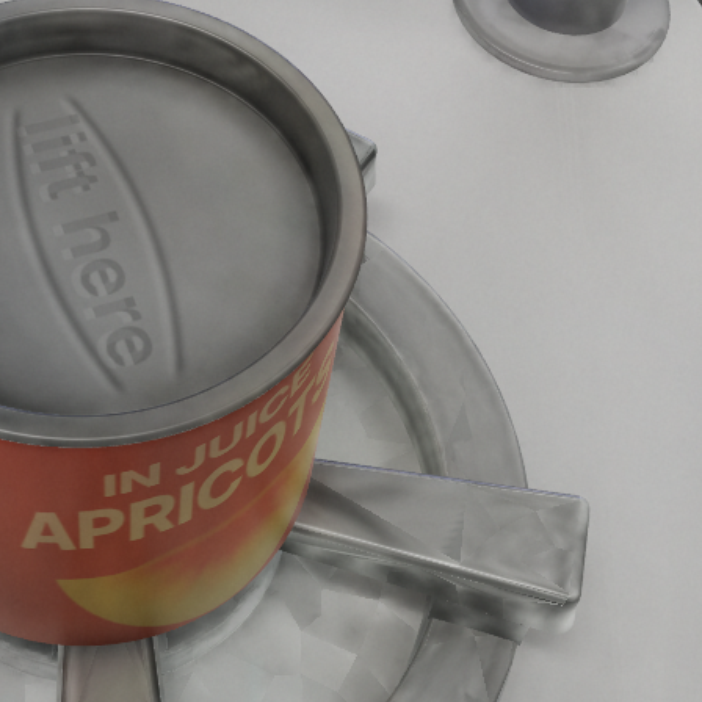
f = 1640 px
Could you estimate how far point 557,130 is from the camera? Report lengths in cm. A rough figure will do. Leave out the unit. 31
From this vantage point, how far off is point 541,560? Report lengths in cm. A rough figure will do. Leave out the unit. 23
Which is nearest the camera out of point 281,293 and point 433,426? point 281,293
